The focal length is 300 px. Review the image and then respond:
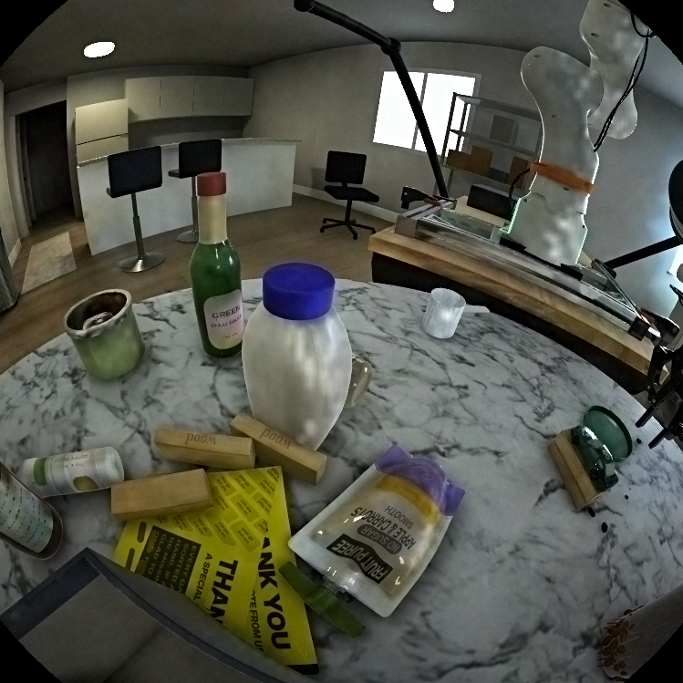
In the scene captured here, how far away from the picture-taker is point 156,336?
0.309 m

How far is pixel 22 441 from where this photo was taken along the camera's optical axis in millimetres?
162

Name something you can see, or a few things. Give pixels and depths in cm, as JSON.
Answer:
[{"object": "round tub", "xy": [115, 345], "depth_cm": 23.4}, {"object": "white bottle", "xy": [299, 391], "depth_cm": 17.4}, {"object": "wooden plank", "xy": [294, 460], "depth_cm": 19.2}, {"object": "fruit puree package", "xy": [390, 495], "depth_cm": 17.4}, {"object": "green sauce bottle", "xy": [217, 301], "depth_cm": 25.2}]

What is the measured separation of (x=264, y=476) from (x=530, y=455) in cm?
24.0

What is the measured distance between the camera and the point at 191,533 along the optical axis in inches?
6.11

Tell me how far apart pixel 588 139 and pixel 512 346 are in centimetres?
38.0

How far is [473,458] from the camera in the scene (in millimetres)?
235

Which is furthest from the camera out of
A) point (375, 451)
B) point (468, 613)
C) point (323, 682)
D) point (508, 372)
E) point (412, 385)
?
point (508, 372)

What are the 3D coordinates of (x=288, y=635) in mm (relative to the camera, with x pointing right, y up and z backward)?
(-30, -167, -113)

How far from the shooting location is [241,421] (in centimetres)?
21.0

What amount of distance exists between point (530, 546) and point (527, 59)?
637 millimetres

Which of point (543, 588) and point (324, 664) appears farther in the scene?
point (543, 588)

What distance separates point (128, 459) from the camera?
0.619ft

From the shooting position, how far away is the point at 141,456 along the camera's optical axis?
19.4 cm

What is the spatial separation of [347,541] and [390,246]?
1.475 ft

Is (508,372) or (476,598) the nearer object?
(476,598)

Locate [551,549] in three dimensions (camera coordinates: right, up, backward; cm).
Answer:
(16.9, -16.7, -16.1)

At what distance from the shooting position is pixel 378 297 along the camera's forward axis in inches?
17.12
